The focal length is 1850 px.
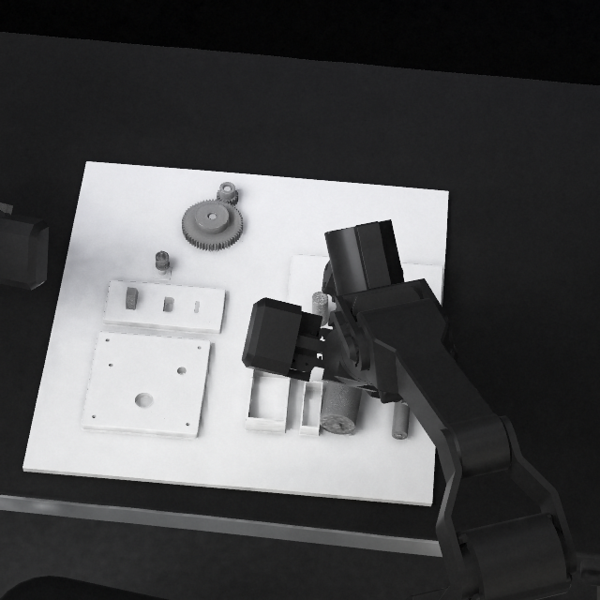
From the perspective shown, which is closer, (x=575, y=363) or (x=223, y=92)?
(x=575, y=363)

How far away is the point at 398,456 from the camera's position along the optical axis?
68.63 inches

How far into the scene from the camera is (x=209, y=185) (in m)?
1.941

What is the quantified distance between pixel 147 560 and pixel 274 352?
1045 millimetres

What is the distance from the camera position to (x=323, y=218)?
191.7cm

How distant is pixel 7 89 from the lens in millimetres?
2027

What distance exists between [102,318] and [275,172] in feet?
0.862

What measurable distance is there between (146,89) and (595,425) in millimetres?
627

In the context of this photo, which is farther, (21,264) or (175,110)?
(175,110)

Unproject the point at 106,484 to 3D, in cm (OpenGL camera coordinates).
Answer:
(-18.1, -17.2, -172.5)

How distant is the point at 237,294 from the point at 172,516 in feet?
0.840

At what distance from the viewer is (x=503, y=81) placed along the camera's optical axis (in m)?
2.053

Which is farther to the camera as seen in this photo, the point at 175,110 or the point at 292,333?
the point at 175,110

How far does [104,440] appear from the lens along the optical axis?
5.731 feet

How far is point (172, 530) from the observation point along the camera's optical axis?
8.537 ft

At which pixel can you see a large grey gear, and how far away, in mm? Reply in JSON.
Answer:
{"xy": [226, 214], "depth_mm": 1891}

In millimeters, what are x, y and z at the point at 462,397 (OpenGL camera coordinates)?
(117, -70, -1331)

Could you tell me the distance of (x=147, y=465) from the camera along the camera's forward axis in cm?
173.1
